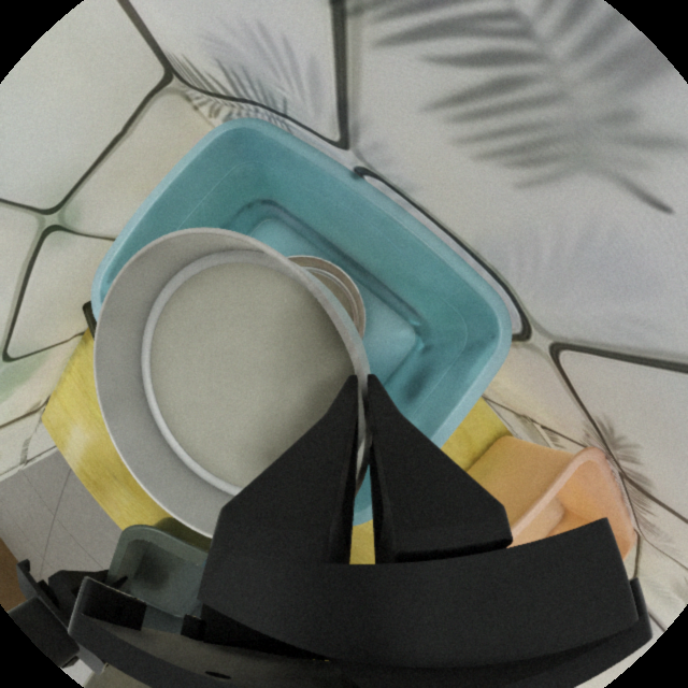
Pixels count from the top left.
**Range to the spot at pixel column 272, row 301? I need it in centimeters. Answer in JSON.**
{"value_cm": 14}

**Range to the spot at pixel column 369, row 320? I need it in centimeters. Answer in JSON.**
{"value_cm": 37}

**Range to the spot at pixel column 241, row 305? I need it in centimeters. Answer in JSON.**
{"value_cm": 14}

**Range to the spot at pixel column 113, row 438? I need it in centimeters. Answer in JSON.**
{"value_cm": 13}

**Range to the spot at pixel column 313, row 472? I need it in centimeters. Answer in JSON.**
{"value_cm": 5}

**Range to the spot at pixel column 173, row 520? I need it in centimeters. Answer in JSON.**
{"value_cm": 20}

